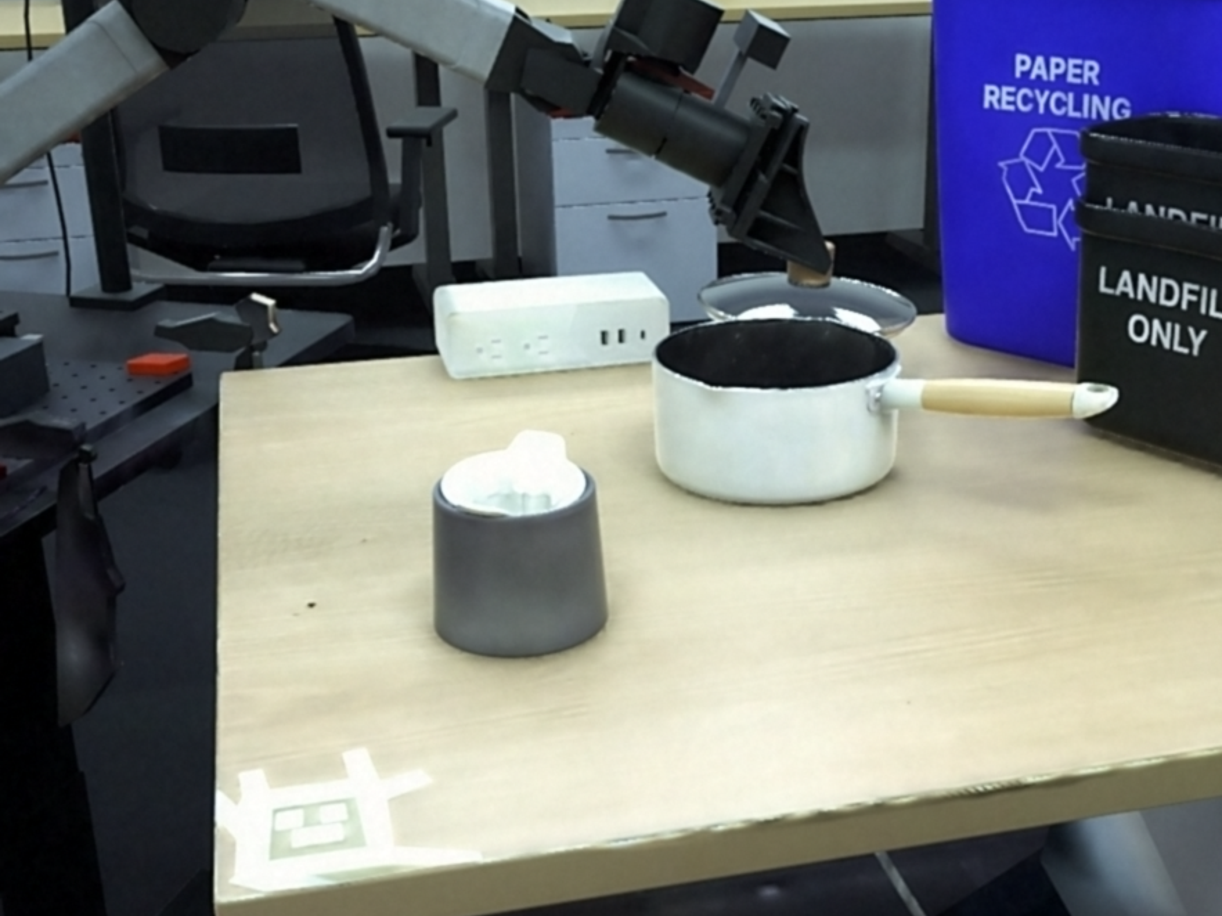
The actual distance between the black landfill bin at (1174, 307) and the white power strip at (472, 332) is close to 0.53 m.
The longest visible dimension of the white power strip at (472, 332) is 0.18 m.
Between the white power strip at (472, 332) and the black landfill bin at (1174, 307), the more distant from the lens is the white power strip.
